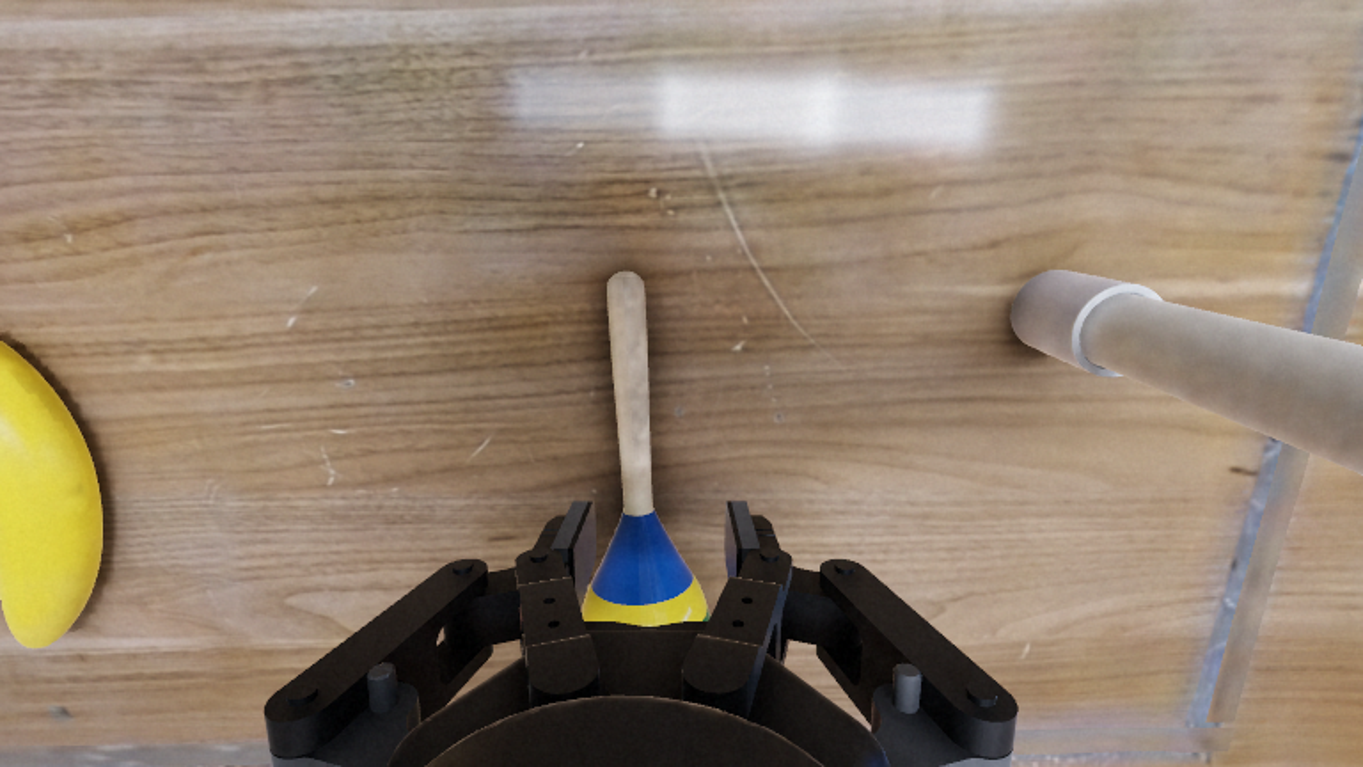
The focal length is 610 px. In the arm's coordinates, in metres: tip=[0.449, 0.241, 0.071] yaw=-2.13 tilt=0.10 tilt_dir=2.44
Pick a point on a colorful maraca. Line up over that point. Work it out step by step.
Colorful maraca: at (636, 556)
Where the gripper would land: (668, 441)
Gap right in the image ≈ -0.013 m
Gap up in the image ≈ -0.036 m
Image right, in the arm's axes = (cos(yaw), sin(yaw)) = (cos(-2.13), sin(-2.13)) = (-0.531, -0.848)
Image up, in the arm's axes = (-sin(yaw), cos(yaw)) = (0.848, -0.531)
Move = gap right * image right + gap up * image up = -0.013 * (-0.531, -0.848) + (-0.036) * (0.848, -0.531) = (-0.024, 0.030) m
New position = tip + move = (0.449, 0.241) + (-0.024, 0.030) = (0.425, 0.271) m
Distance to move = sqrt((-0.024)^2 + 0.030^2) = 0.038 m
Lined up before the move (within 0.02 m)? 0.038 >= 0.02, so no
